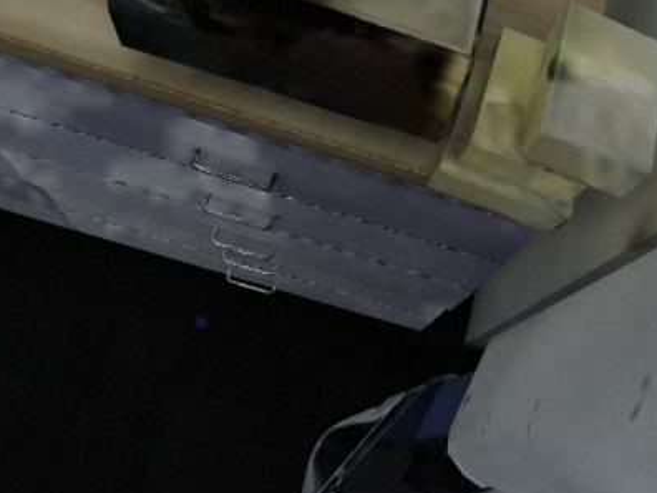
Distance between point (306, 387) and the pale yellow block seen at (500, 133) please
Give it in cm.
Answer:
97.8 cm
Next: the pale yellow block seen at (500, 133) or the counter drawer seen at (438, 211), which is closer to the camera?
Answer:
the pale yellow block
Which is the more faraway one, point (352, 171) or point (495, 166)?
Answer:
point (352, 171)
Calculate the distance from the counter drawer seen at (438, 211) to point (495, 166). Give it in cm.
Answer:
15.0 cm
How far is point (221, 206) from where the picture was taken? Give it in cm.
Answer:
99.1 cm
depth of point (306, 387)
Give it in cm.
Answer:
146.8 cm
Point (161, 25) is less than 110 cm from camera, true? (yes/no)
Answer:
yes
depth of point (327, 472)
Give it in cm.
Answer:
112.5 cm
